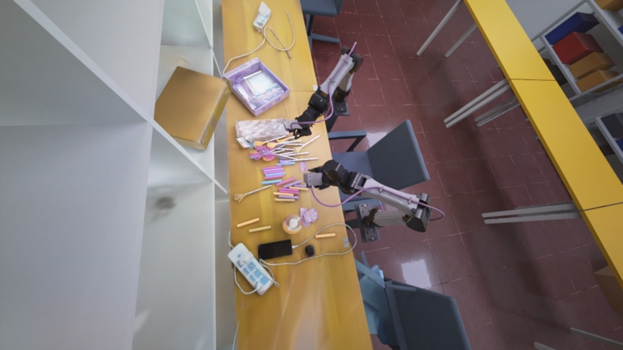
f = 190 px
What's the distance between the lilac box at (252, 84) and the clear plastic bag at (264, 129) in metres? Format: JSON

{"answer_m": 0.351}

What's the depth to the clear plastic bag at (264, 129) in metres? Format: JSON

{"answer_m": 1.095}

Is it the case that the white charger cable at (292, 247) lies farther from the camera than point (260, 23)? Format: JSON

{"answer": false}

The cardboard box at (195, 118) vs the lilac box at (252, 84): is the first one nearer the camera? Format: JSON

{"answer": true}

What's farther from the viewpoint: point (421, 337) or point (260, 29)? Format: JSON

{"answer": "point (260, 29)"}

